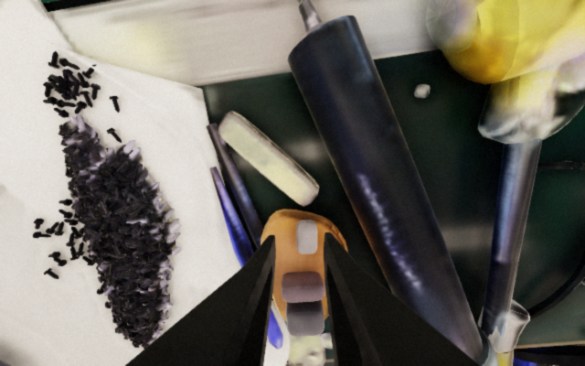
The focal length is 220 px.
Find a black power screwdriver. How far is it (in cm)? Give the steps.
Pixel: (359, 156)
Edge pixels: (350, 202), (418, 174)
Apparent span = √((418 − 350)² + (202 − 174)²) = 74 px
Real span ≈ 3.6 cm
Depth = focal length × real span / apparent span = 220 × 3.6 / 74 = 10.7 cm
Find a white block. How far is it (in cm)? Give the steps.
Pixel: (304, 191)
Edge pixels: (222, 119), (314, 198)
Apparent span = √((314 − 222)² + (198 − 119)²) = 121 px
Real span ≈ 7.3 cm
Depth = focal length × real span / apparent span = 220 × 7.3 / 121 = 13.3 cm
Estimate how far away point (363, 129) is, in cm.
9.8
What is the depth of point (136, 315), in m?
0.152
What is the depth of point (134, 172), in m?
0.136
